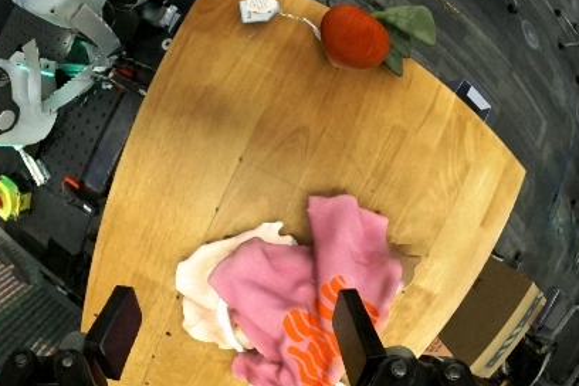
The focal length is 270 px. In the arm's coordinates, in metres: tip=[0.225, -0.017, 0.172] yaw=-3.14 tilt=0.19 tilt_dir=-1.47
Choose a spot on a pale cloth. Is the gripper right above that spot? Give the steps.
Pale cloth: at (189, 276)
Going straight down, the gripper lands at: (249, 194)
Gap right in the image ≈ -0.075 m
Gap up in the image ≈ -0.098 m
Image right, in the arm's axes = (cos(yaw), sin(yaw)) = (cos(-3.14), sin(-3.14)) = (-1.000, -0.002)
Image up, in the arm's axes = (-sin(yaw), cos(yaw)) = (0.002, -1.000)
Move = gap right · image right + gap up · image up = -0.075 · (-1.000, -0.002) + (-0.098) · (0.002, -1.000) = (0.075, 0.098) m
Target = tip + move = (0.225, -0.017) + (0.075, 0.098) = (0.300, 0.081) m
Length of the move = √(0.075² + 0.098²) = 0.123 m
Lined up (within 0.02 m)? 0.123 ≥ 0.02, so no
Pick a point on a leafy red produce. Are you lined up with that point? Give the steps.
Leafy red produce: at (359, 44)
Going straight down, the gripper lands at: (249, 194)
Gap right in the image ≈ 0.108 m
Gap up in the image ≈ 0.164 m
Image right, in the arm's axes = (cos(yaw), sin(yaw)) = (cos(-3.14), sin(-3.14)) = (-1.000, -0.002)
Image up, in the arm's axes = (-sin(yaw), cos(yaw)) = (0.002, -1.000)
Move = gap right · image right + gap up · image up = 0.108 · (-1.000, -0.002) + 0.164 · (0.002, -1.000) = (-0.108, -0.164) m
Target = tip + move = (0.225, -0.017) + (-0.108, -0.164) = (0.117, -0.181) m
Length of the move = √((-0.108)² + (-0.164)²) = 0.196 m
Lined up (within 0.02 m)? 0.196 ≥ 0.02, so no
